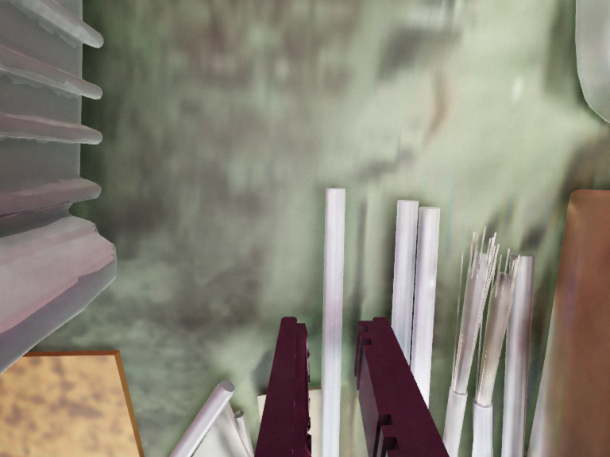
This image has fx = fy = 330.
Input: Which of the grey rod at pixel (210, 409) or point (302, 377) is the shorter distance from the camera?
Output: Point (302, 377)
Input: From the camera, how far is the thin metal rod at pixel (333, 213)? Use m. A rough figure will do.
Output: 0.08 m
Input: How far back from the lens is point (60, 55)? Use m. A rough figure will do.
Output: 0.06 m
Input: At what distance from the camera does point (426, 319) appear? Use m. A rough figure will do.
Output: 0.08 m
